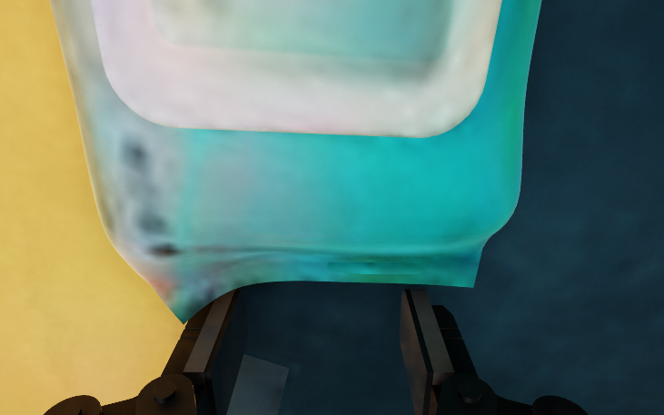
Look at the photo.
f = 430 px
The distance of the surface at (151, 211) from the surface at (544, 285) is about 14.0 cm.
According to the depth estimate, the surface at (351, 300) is 15.9 cm from the camera.
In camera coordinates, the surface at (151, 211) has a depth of 8.8 cm.
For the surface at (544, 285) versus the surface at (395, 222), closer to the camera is the surface at (395, 222).
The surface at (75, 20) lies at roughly 7.7 cm from the camera.
